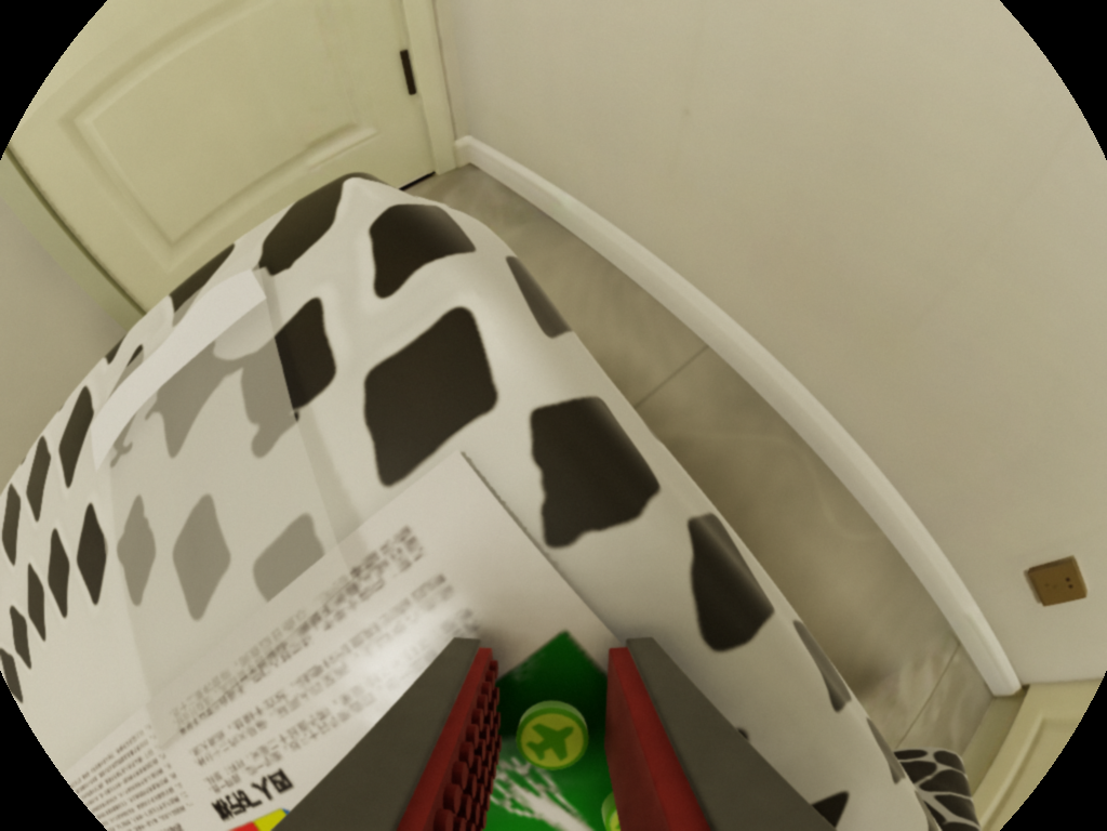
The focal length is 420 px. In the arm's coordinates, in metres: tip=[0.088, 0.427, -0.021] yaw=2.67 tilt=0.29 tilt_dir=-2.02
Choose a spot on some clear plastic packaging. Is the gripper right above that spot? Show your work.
Clear plastic packaging: pixel (248, 535)
Where the gripper would land: (553, 700)
Error right in the image ≈ -0.065 m
Error up in the image ≈ 0.025 m
Image right, in the arm's axes = (cos(yaw), sin(yaw)) = (cos(2.67), sin(2.67)) = (-0.891, 0.454)
Image up, in the arm's axes = (-sin(yaw), cos(yaw)) = (-0.454, -0.891)
Move = error right * image right + error up * image up = -0.065 * (-0.891, 0.454) + 0.025 * (-0.454, -0.891) = (0.047, -0.052) m
New position = tip + move = (0.088, 0.427) + (0.047, -0.052) = (0.135, 0.375) m
Distance to move = sqrt(0.047^2 + (-0.052)^2) = 0.070 m
Lined up (within 0.02 m)? 0.070 >= 0.02, so no
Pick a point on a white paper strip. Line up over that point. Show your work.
White paper strip: pixel (177, 345)
Where the gripper would land: (553, 700)
Error right in the image ≈ -0.112 m
Error up in the image ≈ 0.075 m
Image right, in the arm's axes = (cos(yaw), sin(yaw)) = (cos(2.67), sin(2.67)) = (-0.891, 0.454)
Image up, in the arm's axes = (-sin(yaw), cos(yaw)) = (-0.454, -0.891)
Move = error right * image right + error up * image up = -0.112 * (-0.891, 0.454) + 0.075 * (-0.454, -0.891) = (0.066, -0.118) m
New position = tip + move = (0.088, 0.427) + (0.066, -0.118) = (0.154, 0.309) m
Distance to move = sqrt(0.066^2 + (-0.118)^2) = 0.135 m
Lined up to begin with (within 0.02 m)? 0.135 >= 0.02, so no
